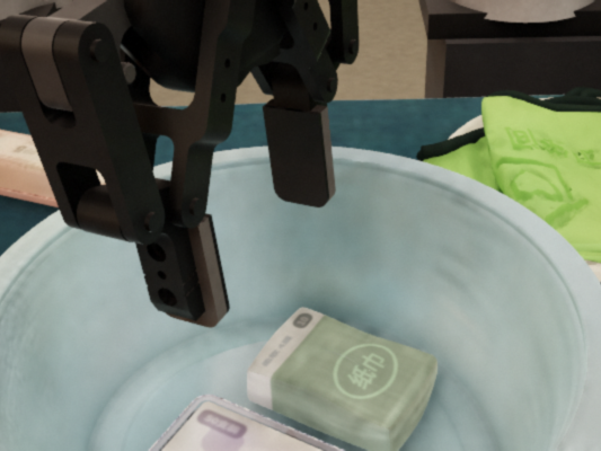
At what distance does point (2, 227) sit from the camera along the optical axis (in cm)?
55.8

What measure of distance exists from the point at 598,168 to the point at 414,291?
18.3 cm

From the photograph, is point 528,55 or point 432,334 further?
point 528,55

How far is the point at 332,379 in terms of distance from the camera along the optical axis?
401 mm

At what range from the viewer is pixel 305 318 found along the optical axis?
43.9 cm

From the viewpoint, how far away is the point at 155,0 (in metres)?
0.21

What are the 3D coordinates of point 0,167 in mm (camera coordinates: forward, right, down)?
(579, -194, -38)

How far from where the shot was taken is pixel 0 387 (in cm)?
34.2

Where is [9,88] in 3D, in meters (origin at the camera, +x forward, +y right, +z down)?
(0.791, -0.257, -0.121)

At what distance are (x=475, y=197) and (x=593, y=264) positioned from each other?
108 millimetres

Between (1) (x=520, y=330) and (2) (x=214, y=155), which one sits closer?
(1) (x=520, y=330)

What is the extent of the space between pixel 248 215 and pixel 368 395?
0.370ft

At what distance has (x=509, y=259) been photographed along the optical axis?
1.296ft

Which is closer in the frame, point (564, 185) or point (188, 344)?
point (188, 344)

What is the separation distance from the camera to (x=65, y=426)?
1.282ft

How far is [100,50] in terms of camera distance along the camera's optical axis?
19.6 centimetres

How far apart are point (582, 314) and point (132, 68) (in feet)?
0.69
